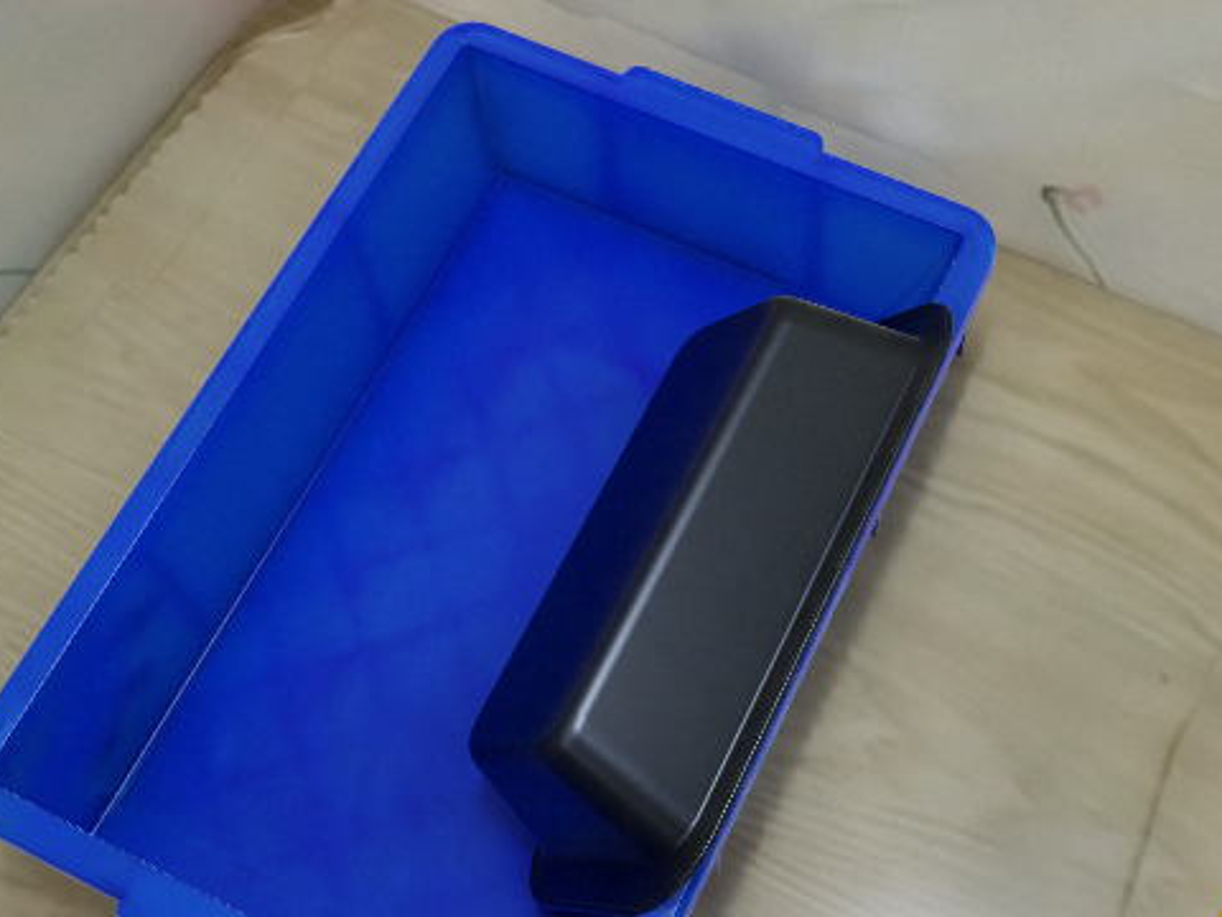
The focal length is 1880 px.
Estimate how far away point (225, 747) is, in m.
0.73
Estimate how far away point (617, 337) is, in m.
0.81
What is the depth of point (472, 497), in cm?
77.5
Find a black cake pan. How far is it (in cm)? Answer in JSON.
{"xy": [619, 696], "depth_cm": 61.4}
